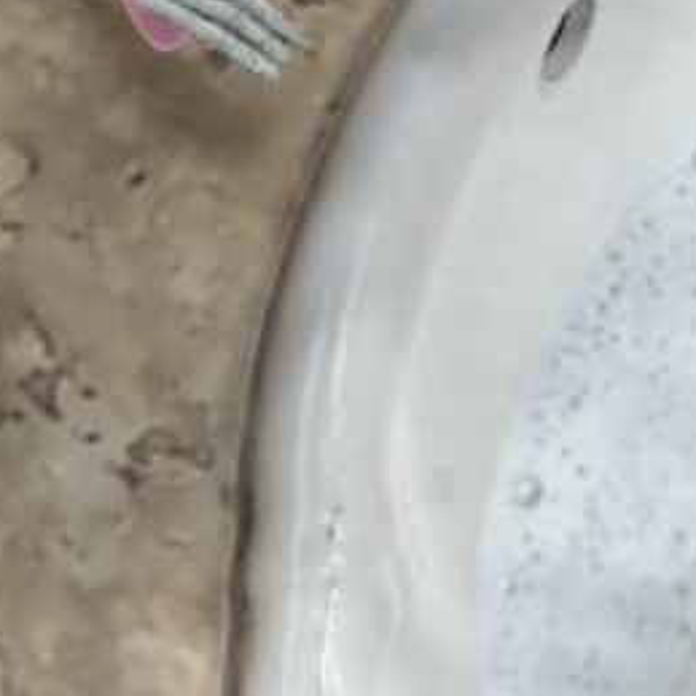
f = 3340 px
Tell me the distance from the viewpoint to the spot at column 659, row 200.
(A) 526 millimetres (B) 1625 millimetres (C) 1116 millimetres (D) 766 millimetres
D
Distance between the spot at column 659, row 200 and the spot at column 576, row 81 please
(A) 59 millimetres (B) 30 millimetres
A
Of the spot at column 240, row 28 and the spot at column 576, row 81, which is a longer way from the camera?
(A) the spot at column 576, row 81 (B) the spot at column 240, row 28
A
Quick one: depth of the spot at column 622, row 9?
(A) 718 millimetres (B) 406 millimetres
A
